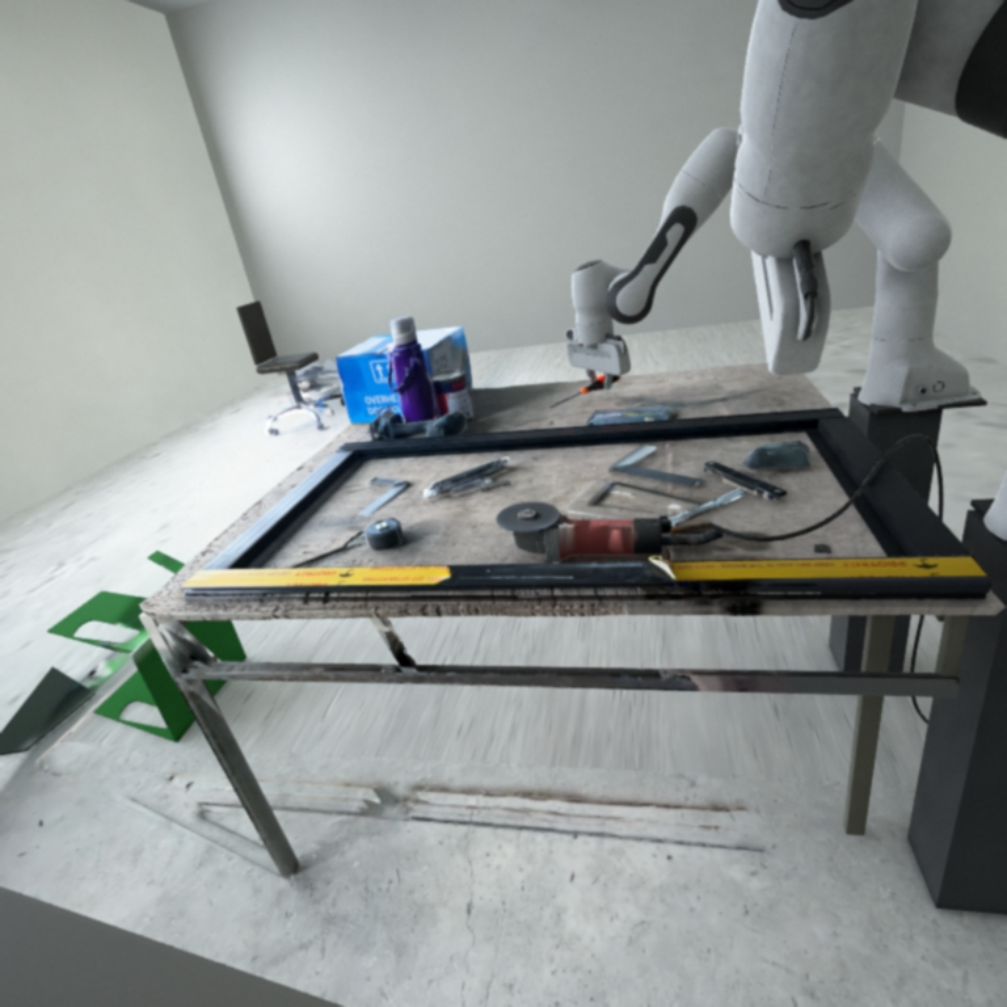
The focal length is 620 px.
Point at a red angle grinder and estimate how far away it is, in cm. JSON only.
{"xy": [560, 539], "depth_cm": 95.5}
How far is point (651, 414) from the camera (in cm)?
146.4
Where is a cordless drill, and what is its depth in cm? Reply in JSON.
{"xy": [394, 422], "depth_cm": 161.1}
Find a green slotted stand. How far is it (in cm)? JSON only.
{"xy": [142, 682], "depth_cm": 212.7}
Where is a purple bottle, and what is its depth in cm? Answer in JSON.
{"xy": [416, 408], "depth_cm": 164.3}
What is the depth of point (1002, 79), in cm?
34.9
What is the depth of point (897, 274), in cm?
128.7
